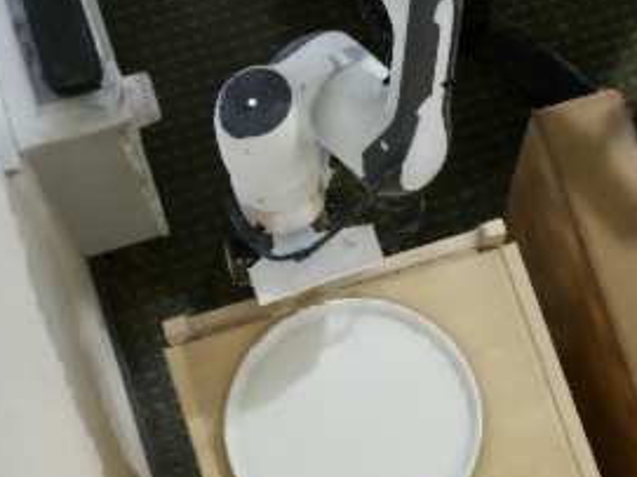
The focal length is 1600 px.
Work out how far the white plate located at (x=327, y=445) is from the spot at (x=464, y=137). Measure in feet. Leave out the unit.
3.3
nearer the camera? the spot at (x=15, y=24) or the white plate located at (x=327, y=445)
white plate located at (x=327, y=445)
the depth at the black oblong case located at (x=69, y=43) in feet? Leave out the unit.
6.3
Estimate the camera's range to the spot at (x=464, y=137). Measure in feet. Leave out the unit.
8.4
Looking at this photo, what's the depth of the spot at (x=311, y=200) in feet? Leave out the unit.
5.2
Please tell me the depth of the spot at (x=539, y=334) as seen from the camera. Measure in feet. Leave out the unit.
5.6
Where along the depth axis is the spot at (x=370, y=97), counting from the camera in feet? Leave out the unit.
4.9
